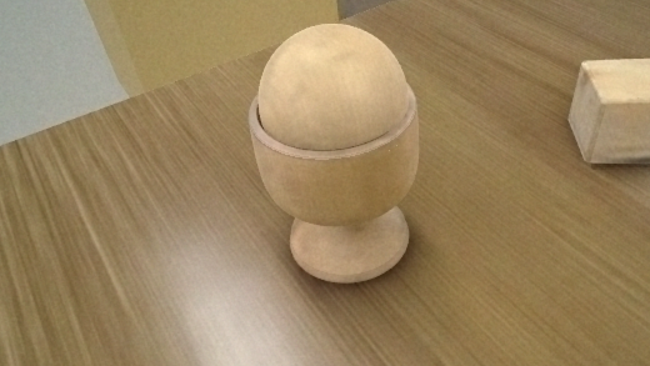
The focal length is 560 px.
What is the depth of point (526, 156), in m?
0.222
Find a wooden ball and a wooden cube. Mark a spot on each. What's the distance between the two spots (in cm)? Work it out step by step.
Wooden ball: pixel (300, 108), depth ≈ 13.8 cm
Wooden cube: pixel (639, 91), depth ≈ 19.9 cm
Offset in the image plane ≈ 11.5 cm
Depth offset = 19.9 − 13.8 = 6.1 cm
Distance = √(offset in the image plane² + depth offset²) = √(11.5² + 6.1²) = 13.0 cm
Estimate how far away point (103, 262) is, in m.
0.195
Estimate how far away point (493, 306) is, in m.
0.172
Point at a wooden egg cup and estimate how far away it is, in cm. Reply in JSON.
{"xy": [336, 247], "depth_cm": 18.0}
